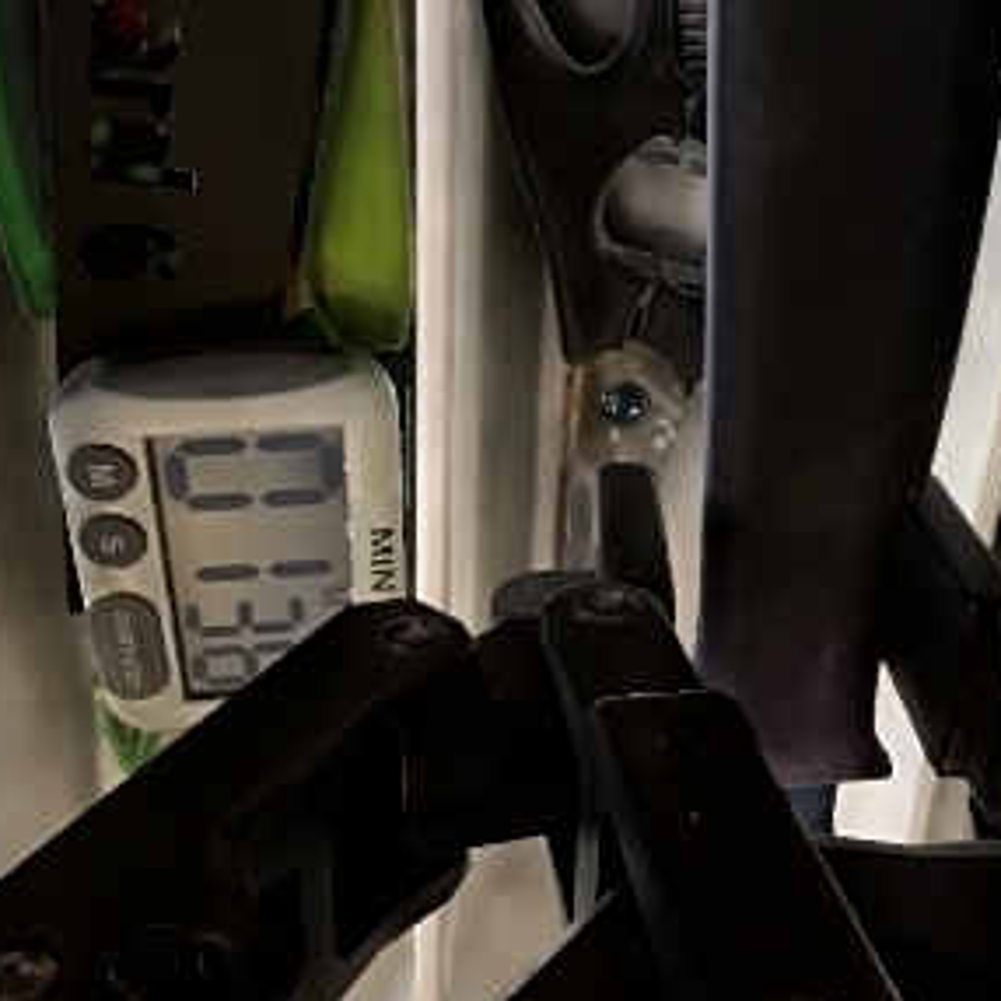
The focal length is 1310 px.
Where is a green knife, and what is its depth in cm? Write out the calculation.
Pixel: (337, 274)
Endpoints: (315, 182), (409, 182)
Span in pixels = 409 - 315 = 94 px
True span ≈ 1.7 cm
Depth = focal length * true span / span in pixels = 1310 * 1.7 / 94 = 23.7 cm
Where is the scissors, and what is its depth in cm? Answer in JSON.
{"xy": [551, 120], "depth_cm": 22.0}
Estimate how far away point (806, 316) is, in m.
0.145
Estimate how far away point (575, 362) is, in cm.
24.3
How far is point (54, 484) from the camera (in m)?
0.266
